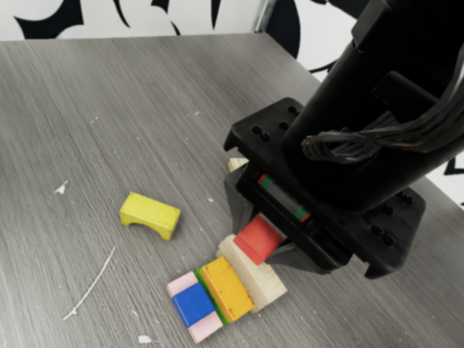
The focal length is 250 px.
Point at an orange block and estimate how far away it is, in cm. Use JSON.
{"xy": [230, 289], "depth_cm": 24.0}
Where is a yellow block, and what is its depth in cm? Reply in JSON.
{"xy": [157, 216], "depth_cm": 26.3}
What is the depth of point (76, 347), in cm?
21.1
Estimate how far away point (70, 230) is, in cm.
26.2
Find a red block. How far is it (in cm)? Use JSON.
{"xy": [261, 246], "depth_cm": 19.8}
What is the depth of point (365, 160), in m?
0.089
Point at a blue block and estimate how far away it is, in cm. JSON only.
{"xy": [194, 310], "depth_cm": 22.0}
